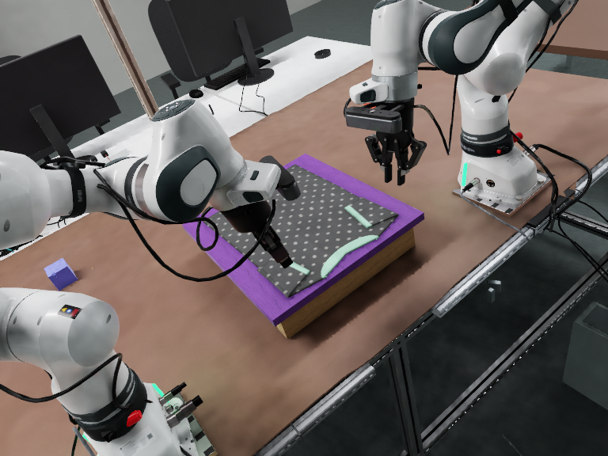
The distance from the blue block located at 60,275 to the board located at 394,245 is 3.2 ft.
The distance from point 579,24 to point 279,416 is 6.6 ft.
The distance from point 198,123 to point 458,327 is 4.9 ft.
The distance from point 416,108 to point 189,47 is 3.7 ft.
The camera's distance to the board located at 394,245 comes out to 3.6 ft.
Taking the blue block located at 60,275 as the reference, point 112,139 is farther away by 2.9 ft.
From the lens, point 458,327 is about 5.9 ft away.
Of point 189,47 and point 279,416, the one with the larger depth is point 189,47.
